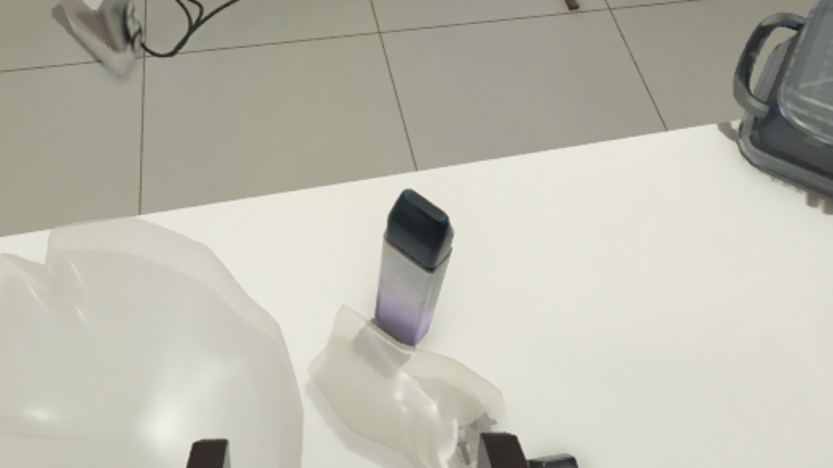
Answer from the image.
Are you pointing at the purple vape pen at column 413, row 308 closely enough that the miss is under 51 mm?
Answer:
Yes
Are you pointing at the small clear plastic bag at column 421, row 387 closely enough that the miss is under 50 mm?
Answer:
No
Are you pointing at point column 386, row 454 closely enough that the miss is under 50 mm?
Answer:
No
How far ahead, along the approach direction, is the small clear plastic bag at column 421, row 387 from the gripper fingers? Answer in millimetres. Digits only.
Answer:
98
The gripper should point straight at the translucent grey case at column 817, row 137. How far must it move in each in-plane direction? Answer in millimetres.
Answer:
right 223, up 20
Point column 786, row 347, left or right of the fingertips, and how much? Answer in millimetres.
Answer:
right 198
Range to the purple vape pen at column 413, row 308? Answer in millimetres. Digits only.
Answer:
289
how much further forward from the gripper tips to the translucent grey case at column 817, row 137
Answer in millimetres. Digits only.
Answer:
182
